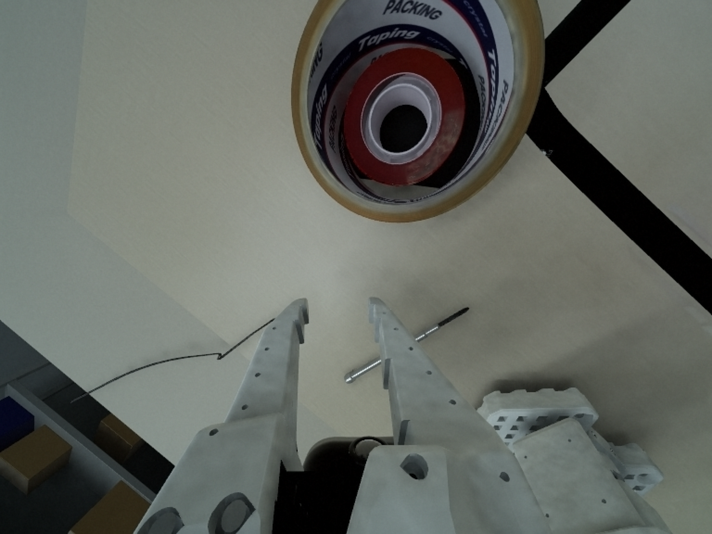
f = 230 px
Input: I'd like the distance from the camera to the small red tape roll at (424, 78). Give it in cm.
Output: 10.0
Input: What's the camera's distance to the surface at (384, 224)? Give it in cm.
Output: 16.0
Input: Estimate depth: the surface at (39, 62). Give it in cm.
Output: 20.2
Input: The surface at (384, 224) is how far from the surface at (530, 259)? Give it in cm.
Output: 9.4
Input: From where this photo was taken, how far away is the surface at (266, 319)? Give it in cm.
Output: 21.5
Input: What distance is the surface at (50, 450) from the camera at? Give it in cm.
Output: 103.0
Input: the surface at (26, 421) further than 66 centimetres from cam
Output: yes
